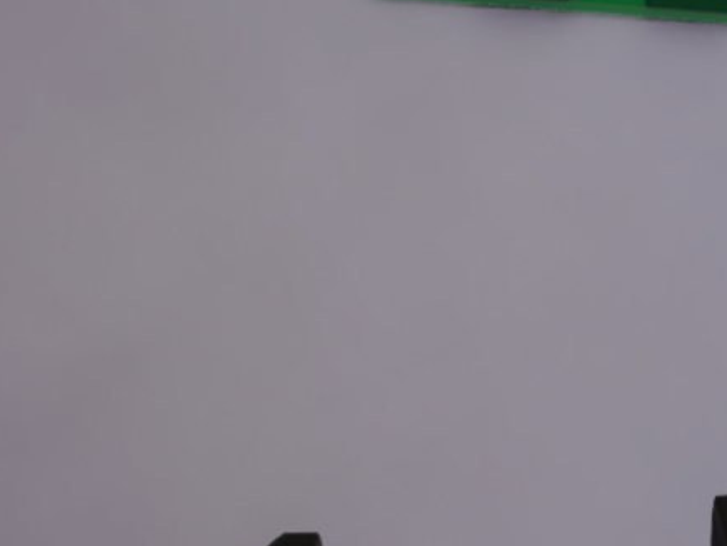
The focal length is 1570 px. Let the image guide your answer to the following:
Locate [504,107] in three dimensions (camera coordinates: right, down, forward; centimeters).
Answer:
(2.5, -2.9, 27.7)

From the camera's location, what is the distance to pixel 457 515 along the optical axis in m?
0.252

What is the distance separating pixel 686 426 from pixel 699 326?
0.019 meters

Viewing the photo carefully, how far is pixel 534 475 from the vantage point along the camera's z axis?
0.260 metres

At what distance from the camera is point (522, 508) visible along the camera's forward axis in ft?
0.845

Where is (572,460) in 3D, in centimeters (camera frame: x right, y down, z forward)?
(3.5, 3.1, 26.4)

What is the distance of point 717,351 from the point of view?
28.2 centimetres

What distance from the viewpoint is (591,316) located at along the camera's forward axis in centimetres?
27.3

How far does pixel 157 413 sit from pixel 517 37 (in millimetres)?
97

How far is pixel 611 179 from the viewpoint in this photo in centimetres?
28.2

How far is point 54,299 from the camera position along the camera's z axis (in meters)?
0.234

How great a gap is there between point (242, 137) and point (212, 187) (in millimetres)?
10

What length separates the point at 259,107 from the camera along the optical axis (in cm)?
25.6

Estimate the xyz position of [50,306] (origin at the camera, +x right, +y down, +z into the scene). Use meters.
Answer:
(-0.045, 0.005, 0.234)

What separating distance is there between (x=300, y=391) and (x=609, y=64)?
0.296 feet

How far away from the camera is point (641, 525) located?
0.266 m
